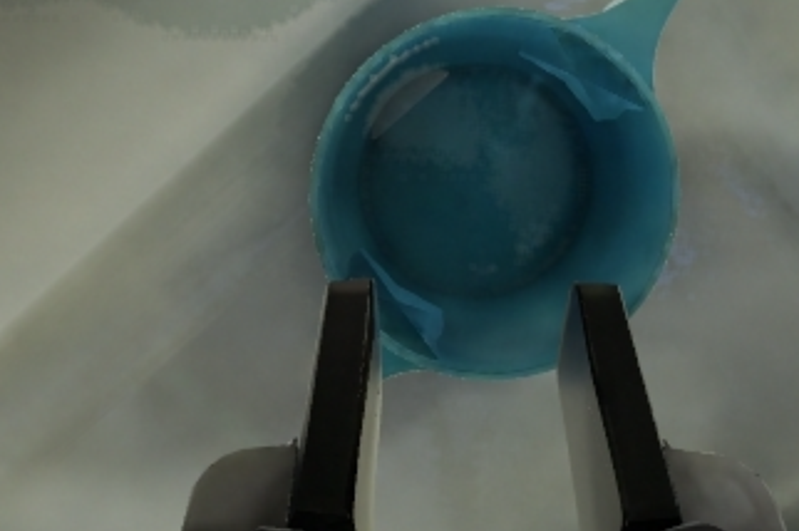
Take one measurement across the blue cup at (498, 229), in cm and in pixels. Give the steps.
Real span ~ 10.1 cm
Opposite edges: (498, 8), (498, 379)
Apparent span = 379 - 8 = 371 px
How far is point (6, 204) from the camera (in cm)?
13.7
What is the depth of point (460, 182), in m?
0.25
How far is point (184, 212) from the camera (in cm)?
23.6
